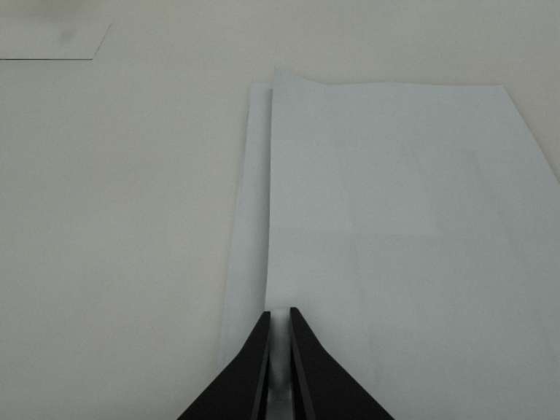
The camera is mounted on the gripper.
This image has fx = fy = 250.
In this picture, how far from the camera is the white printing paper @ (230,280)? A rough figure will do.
6 inches
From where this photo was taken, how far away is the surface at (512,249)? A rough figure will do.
6 inches
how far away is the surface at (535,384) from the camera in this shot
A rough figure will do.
5 inches
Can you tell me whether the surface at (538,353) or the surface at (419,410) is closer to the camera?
The surface at (419,410)
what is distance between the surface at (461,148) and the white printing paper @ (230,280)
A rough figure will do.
8 inches
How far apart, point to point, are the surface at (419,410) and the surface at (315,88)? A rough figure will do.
9 inches
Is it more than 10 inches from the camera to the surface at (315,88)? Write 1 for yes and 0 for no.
0
